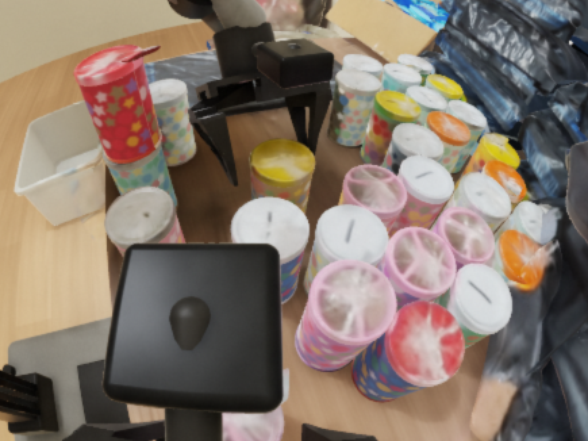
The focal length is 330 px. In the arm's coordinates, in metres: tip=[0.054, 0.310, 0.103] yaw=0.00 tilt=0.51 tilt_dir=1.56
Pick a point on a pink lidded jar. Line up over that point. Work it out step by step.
Pink lidded jar: pixel (310, 337)
Going straight down, the gripper lands at: (242, 432)
Offset right in the image ≈ 0.052 m
Offset up in the image ≈ 0.071 m
Image right, in the arm's axes = (cos(yaw), sin(yaw)) = (cos(0.00), sin(0.00)) = (1.000, 0.000)
Image up, in the arm's axes = (-sin(yaw), cos(yaw)) = (0.000, 1.000)
Move = offset right × image right + offset up × image up = 0.052 × (1.000, 0.000) + 0.071 × (0.000, 1.000) = (0.052, 0.071) m
New position = tip + move = (0.054, 0.310) + (0.052, 0.071) = (0.106, 0.381) m
Length of the move = √(0.052² + 0.071²) = 0.088 m
Lined up already (within 0.02 m)? 0.088 ≥ 0.02, so no
